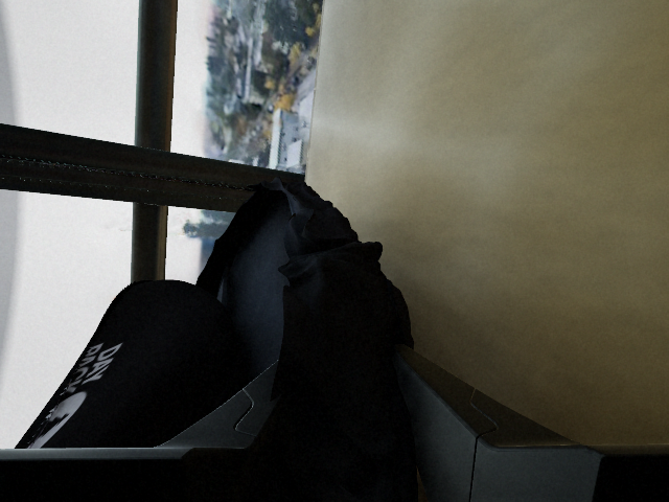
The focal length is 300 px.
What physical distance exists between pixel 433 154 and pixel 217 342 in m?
0.159

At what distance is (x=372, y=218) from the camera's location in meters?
0.223

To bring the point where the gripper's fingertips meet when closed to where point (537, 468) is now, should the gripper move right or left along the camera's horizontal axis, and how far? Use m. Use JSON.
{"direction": "right", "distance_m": 0.023}

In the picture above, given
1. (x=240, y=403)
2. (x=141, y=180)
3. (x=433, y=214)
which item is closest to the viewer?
(x=240, y=403)

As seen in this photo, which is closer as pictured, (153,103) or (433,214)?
(433,214)

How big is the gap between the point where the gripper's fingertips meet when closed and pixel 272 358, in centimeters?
6.9

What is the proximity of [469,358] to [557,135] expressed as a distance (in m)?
0.099

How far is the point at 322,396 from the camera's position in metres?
0.071

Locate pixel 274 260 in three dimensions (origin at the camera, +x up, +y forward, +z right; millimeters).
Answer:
(-7, 202, -40)

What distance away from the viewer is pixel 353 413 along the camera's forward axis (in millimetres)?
72

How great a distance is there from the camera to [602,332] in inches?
3.83

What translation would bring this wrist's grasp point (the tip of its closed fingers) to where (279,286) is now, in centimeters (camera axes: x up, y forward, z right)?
(1.7, 7.4, -3.7)

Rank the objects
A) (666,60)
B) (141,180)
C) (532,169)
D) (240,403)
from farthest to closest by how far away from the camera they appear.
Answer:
(141,180)
(532,169)
(666,60)
(240,403)

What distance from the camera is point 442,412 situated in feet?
0.215

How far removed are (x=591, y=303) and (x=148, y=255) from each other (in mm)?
406

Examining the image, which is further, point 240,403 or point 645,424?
point 645,424

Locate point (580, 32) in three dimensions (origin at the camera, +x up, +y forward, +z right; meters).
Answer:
(0.077, 0.107, 0.087)

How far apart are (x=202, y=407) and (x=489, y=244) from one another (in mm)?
158

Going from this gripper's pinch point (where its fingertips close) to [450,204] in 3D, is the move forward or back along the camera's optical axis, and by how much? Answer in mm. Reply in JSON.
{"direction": "forward", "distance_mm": 52}

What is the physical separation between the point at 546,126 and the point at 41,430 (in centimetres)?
26.2

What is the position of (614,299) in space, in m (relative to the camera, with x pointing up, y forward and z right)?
(-0.015, 0.095, 0.088)

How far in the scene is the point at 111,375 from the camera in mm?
157

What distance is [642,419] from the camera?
0.088 m

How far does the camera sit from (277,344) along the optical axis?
0.160 meters

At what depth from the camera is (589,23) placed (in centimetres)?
10.5

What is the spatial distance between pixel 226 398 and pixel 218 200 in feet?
0.857

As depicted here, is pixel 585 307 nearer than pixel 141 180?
Yes
